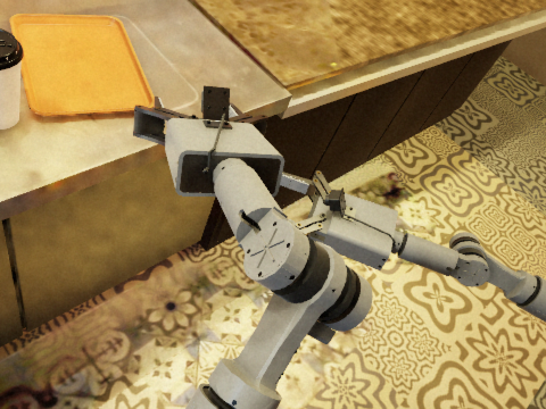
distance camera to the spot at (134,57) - 96.5 cm
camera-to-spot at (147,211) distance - 121.3 cm
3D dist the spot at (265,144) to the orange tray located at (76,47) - 68.3 cm
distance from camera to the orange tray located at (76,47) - 95.3 cm
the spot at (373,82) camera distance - 132.5 cm
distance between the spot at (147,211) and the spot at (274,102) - 43.7 cm
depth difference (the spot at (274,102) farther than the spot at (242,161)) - 61.8 cm
